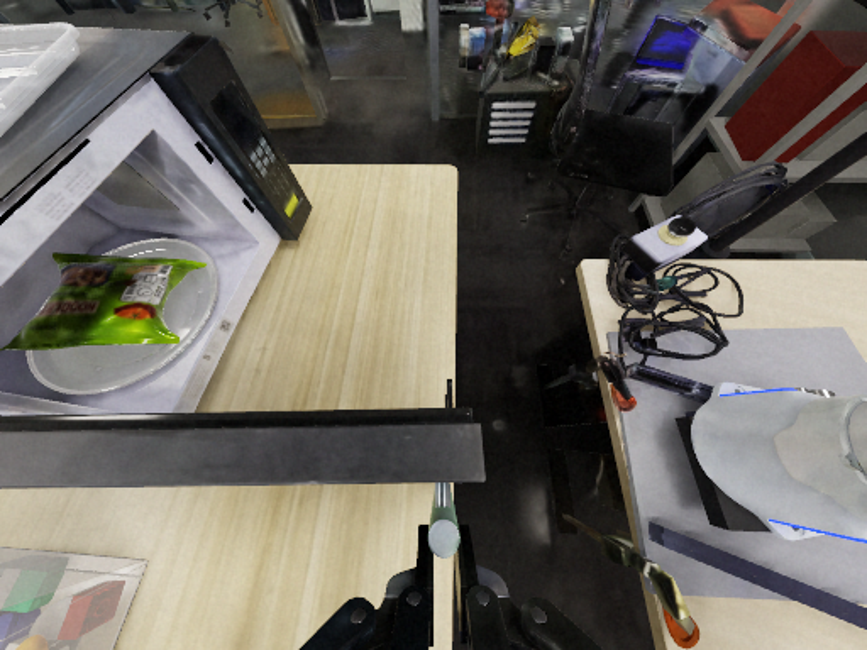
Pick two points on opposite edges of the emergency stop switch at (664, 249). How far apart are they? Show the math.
Actual size ≈ 8.1 cm
Endpoints: (652, 226), (671, 263)
Apparent size = √((671 − 652)² + (263 − 226)²) = 42 px
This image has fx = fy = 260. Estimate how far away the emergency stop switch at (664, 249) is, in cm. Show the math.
Depth = focal length × actual size / apparent size = 260 × 8.1 / 42 = 50.1 cm
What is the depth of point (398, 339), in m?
0.405
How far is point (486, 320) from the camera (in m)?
1.394
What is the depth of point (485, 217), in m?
1.691
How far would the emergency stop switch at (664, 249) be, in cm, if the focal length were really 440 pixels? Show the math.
Depth = focal length × actual size / apparent size = 440 × 8.1 / 42 = 84.9 cm
